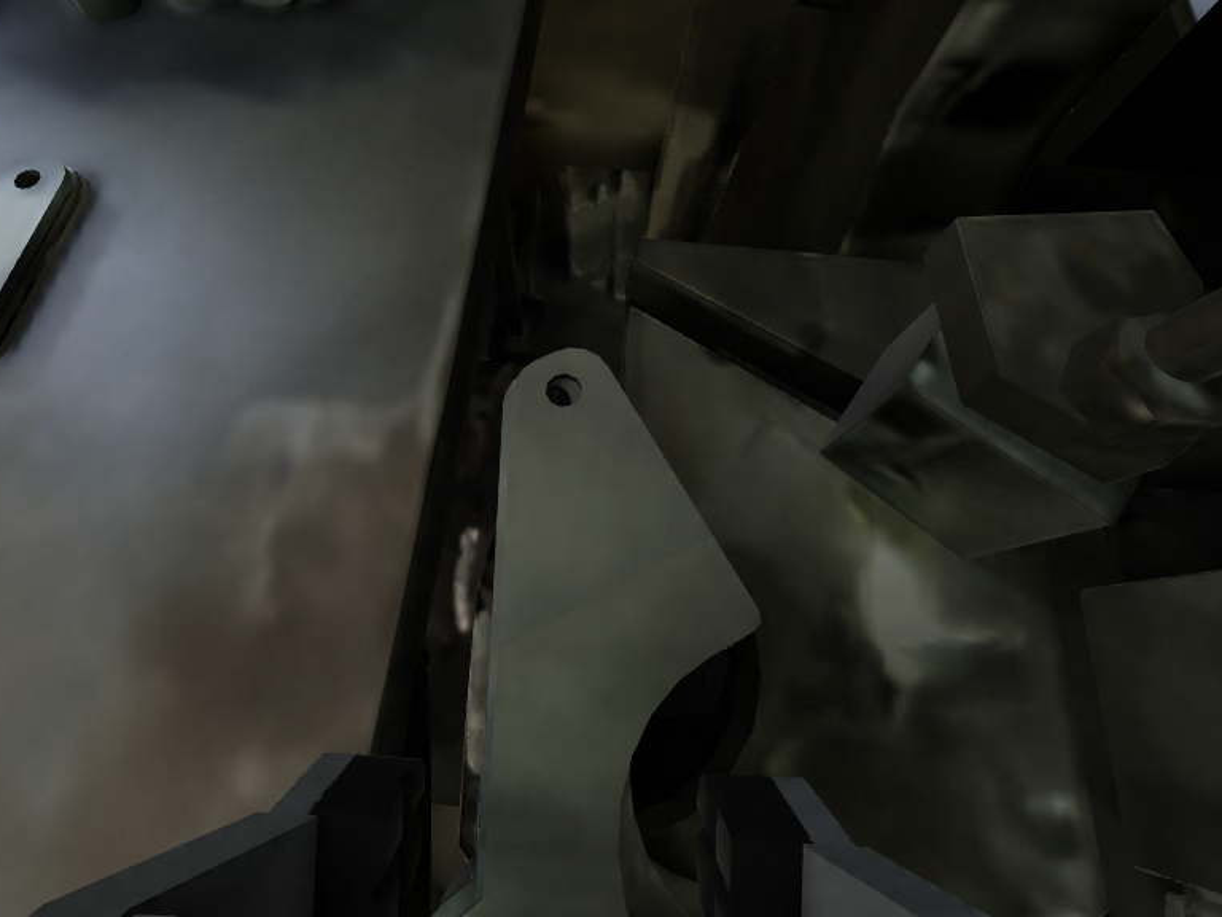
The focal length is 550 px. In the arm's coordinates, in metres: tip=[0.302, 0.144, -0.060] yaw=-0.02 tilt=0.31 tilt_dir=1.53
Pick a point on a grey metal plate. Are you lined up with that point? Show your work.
Grey metal plate: at (626, 561)
Going straight down, the gripper lands at: (560, 797)
Offset right in the picture: about 0.011 m
Offset up in the picture: about 0.039 m
Picture right, in the arm's axes = (cos(yaw), sin(yaw)) = (cos(-0.02), sin(-0.02)) = (1.000, -0.020)
Picture up, in the arm's axes = (-sin(yaw), cos(yaw)) = (0.020, 1.000)
Move = offset right * picture right + offset up * picture up = 0.011 * (1.000, -0.020) + 0.039 * (0.020, 1.000) = (0.012, 0.039) m
Goal = tip + move = (0.302, 0.144) + (0.012, 0.039) = (0.314, 0.183) m
Distance to move = sqrt(0.012^2 + 0.039^2) = 0.041 m
Lined up (within 0.02 m)? 0.041 >= 0.02, so no
